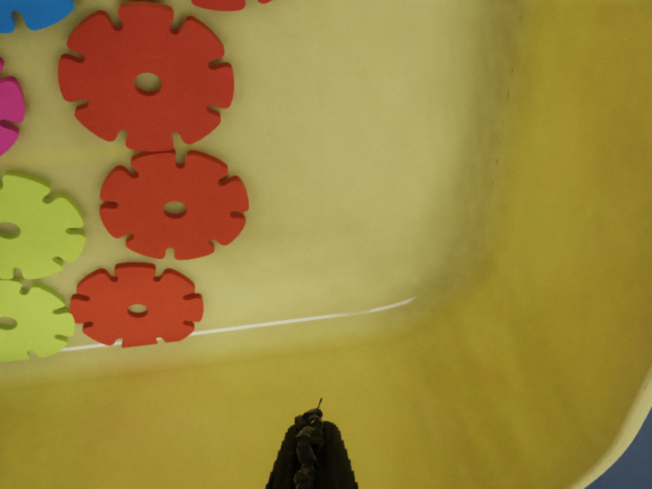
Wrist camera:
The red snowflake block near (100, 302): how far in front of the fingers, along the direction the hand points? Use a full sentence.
Counting only the direction the gripper points, the red snowflake block near (100, 302) is ahead of the jaw tips by 70 millimeters.
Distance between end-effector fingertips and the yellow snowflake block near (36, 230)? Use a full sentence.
The gap from the gripper tips to the yellow snowflake block near (36, 230) is around 94 millimeters.
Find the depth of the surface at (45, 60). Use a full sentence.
The camera sees the surface at (45, 60) at a depth of 147 millimeters.
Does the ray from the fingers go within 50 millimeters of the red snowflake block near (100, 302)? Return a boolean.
false
